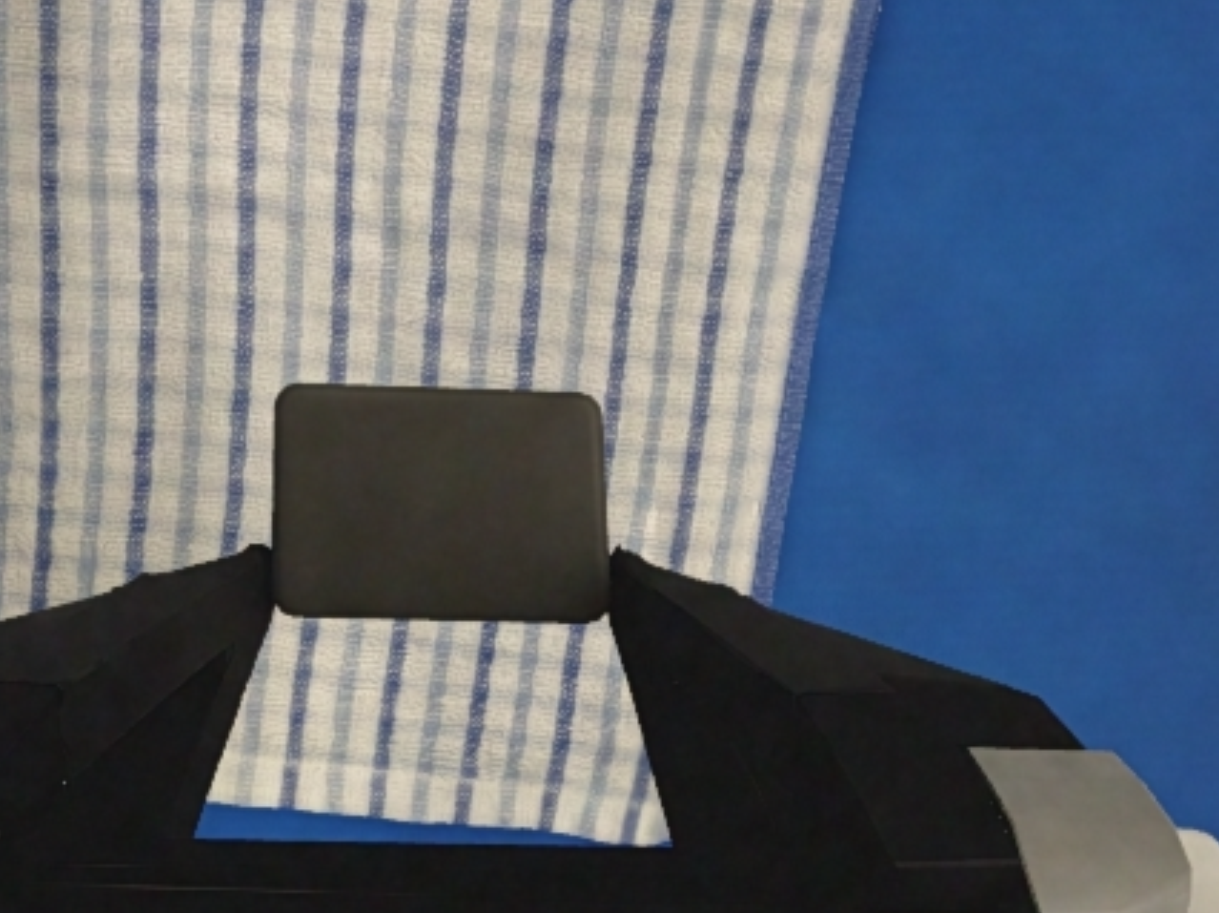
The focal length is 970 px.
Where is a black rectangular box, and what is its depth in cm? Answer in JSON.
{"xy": [450, 516], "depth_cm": 15.6}
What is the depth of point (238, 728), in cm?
29.9
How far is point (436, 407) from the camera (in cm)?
15.3
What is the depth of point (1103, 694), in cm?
30.7
